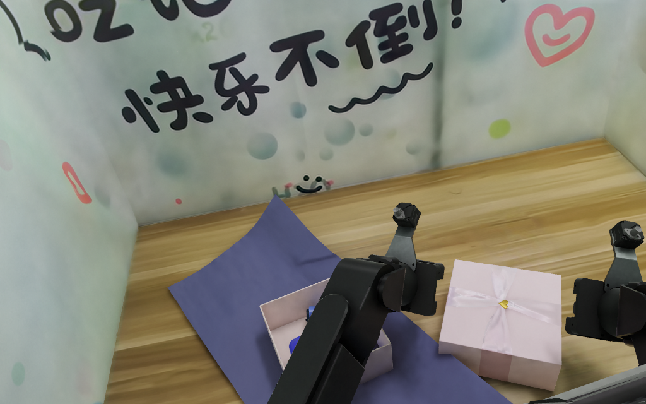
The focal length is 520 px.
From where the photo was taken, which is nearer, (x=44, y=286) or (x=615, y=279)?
(x=615, y=279)

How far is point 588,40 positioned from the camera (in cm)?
95.5

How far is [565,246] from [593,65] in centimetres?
36.6

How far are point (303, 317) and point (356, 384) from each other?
292 millimetres

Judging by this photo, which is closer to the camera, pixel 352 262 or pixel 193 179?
pixel 352 262

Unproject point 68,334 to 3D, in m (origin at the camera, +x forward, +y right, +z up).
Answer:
(0.714, -0.352, -0.183)

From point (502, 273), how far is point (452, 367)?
0.169m

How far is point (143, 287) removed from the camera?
3.118 ft

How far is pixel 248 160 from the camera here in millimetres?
1002

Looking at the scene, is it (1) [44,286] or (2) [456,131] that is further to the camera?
(2) [456,131]

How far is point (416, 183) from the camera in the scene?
3.521 ft

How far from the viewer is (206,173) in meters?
1.014

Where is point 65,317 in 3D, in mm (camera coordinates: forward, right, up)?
(716, -356, -159)

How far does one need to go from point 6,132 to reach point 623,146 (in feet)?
3.557

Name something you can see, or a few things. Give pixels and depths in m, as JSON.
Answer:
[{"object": "gift box lid", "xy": [516, 317], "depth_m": 0.721}]

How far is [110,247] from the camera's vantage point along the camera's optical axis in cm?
92.5

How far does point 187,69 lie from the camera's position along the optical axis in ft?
2.798

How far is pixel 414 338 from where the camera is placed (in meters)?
0.763
